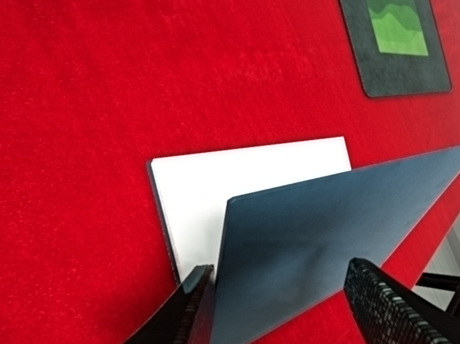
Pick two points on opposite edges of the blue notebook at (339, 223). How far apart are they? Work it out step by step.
Actual size ≈ 21.9 cm
Endpoints: (172, 266), (437, 198)
Size in the image = √((437 − 172)² + (266 − 198)²) = 274 px
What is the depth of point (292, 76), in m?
0.269
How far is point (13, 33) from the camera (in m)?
0.156
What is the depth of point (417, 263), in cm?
34.7
